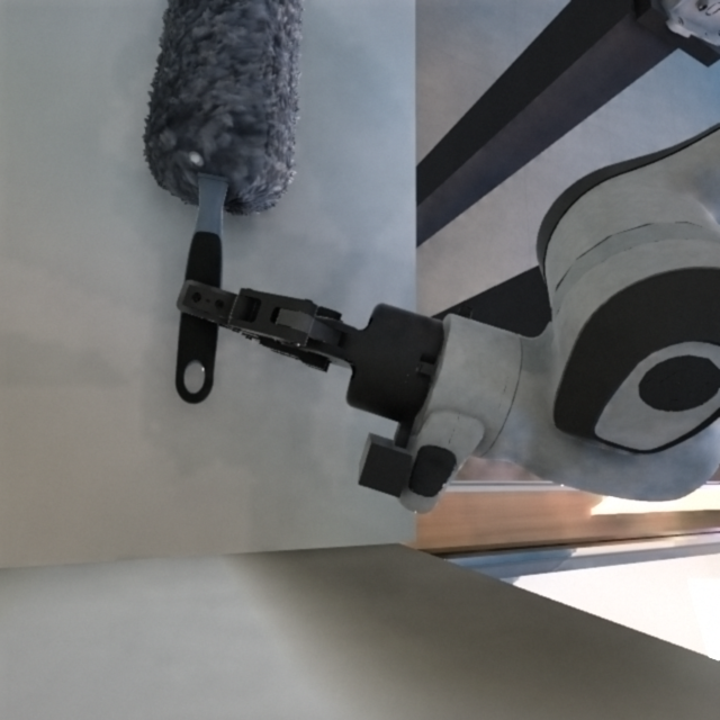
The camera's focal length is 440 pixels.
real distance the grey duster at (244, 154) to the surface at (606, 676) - 358 mm
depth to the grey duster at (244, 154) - 323 mm
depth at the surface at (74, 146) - 356 mm
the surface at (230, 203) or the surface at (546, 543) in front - the surface at (230, 203)
